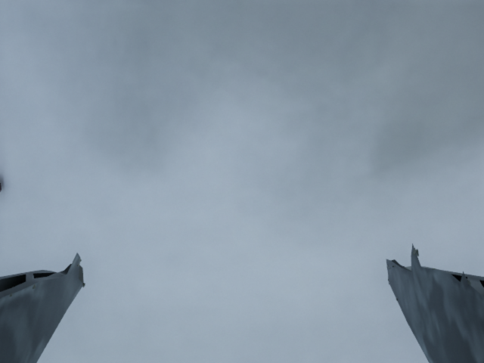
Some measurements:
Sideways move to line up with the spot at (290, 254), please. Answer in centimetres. right: 1.9 cm
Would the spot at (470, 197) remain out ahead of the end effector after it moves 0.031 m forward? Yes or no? yes
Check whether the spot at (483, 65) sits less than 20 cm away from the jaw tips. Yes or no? yes
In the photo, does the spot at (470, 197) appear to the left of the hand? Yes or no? no
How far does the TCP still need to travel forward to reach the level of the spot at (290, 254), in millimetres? 47 mm
